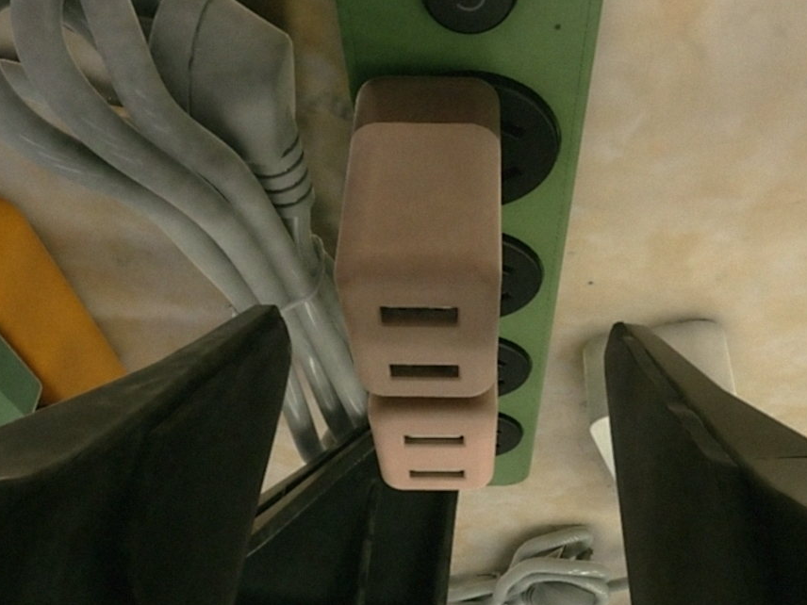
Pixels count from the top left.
Give the lateral move that would center the gripper on the surface at [147, 316]. In metres, please. -> left: 0.109
Say whether the arm needs to shift left or right to align with the surface at [597, 245]. -> right
How far apart sideways are the gripper tips and the surface at [782, 65], and in what direction? In metres, please. -> right: 0.072
remaining gripper advance to the surface at [147, 316]? In metres, please. Leave out the unit. -> 0.069
